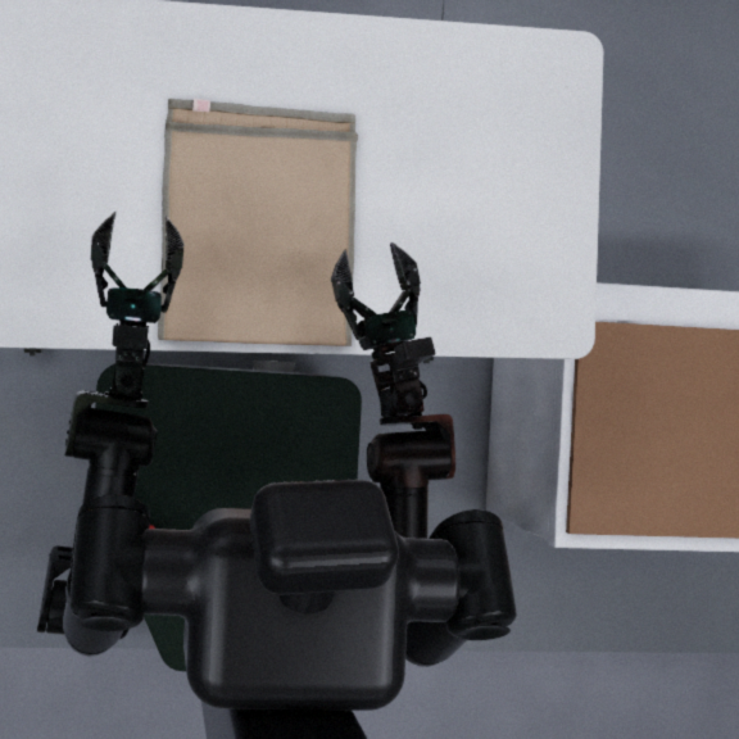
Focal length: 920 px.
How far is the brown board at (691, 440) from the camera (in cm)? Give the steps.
Real span ≈ 47.3 cm
Endpoints: (686, 537), (697, 327)
Span in the image = √((697 − 686)² + (537 − 327)²) = 210 px
Depth = focal length × real span / span in the image = 920 × 47.3 / 210 = 207.2 cm
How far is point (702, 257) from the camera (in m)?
2.567
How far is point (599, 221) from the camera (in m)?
2.526
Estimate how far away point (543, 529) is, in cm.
212.1
